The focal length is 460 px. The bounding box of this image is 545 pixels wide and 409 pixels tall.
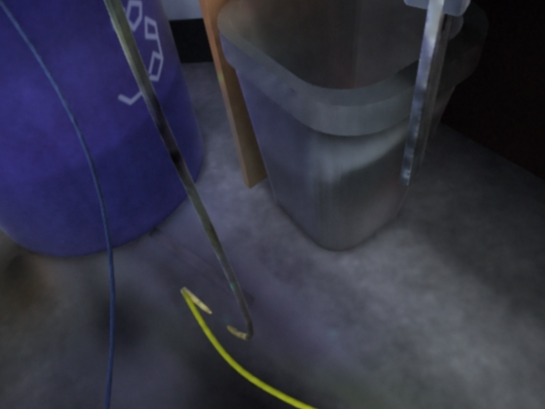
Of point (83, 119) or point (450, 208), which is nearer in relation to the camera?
point (83, 119)

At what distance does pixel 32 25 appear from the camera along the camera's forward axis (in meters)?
0.534

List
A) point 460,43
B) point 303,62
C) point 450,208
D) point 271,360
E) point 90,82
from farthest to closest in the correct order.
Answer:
point 450,208 > point 303,62 > point 271,360 > point 90,82 > point 460,43

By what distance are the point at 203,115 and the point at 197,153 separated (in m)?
0.175

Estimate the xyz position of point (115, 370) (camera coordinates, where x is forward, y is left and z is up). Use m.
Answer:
(0.727, 0.248, -0.262)

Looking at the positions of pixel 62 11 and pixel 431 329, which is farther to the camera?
pixel 431 329

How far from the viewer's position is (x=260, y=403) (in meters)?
0.673

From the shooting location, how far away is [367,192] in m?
0.648

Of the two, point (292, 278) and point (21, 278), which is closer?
point (292, 278)

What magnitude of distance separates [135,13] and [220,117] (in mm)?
432

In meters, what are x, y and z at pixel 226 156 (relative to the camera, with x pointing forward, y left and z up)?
(0.987, 0.098, 0.102)

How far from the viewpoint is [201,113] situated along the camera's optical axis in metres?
1.083

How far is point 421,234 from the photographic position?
0.815 metres

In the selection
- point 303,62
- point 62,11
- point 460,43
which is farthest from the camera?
point 303,62

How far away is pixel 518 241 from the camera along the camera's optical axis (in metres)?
0.786

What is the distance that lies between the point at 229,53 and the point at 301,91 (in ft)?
0.486

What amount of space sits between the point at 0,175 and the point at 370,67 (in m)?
0.593

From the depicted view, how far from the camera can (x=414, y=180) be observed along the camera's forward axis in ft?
2.920

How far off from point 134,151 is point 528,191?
2.296ft

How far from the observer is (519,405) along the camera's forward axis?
24.96 inches

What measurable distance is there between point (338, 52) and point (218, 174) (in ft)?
1.138

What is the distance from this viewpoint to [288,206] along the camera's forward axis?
2.722 ft

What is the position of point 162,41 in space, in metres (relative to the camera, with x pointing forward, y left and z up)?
(0.737, 0.176, 0.261)
